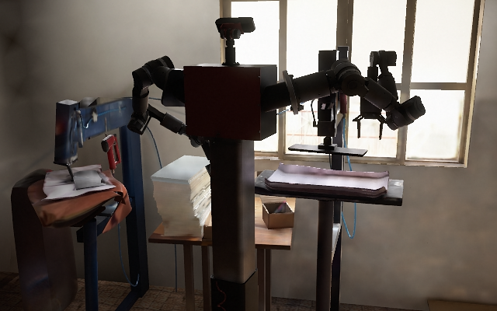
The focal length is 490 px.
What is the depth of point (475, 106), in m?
2.79
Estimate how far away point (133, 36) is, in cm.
307.4
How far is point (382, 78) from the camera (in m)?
2.04
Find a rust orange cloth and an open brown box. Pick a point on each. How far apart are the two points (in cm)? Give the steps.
Rust orange cloth: pixel (64, 214), depth ≈ 225.7 cm
Open brown box: pixel (270, 207), depth ≈ 270.5 cm
Difference in the image plane ≈ 97.7 cm
Depth difference = 270.5 − 225.7 = 44.8 cm
Total distance = √(difference in the image plane² + depth difference²) = √(97.7² + 44.8²) = 107.5 cm
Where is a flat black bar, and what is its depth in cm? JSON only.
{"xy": [330, 147], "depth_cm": 219.5}
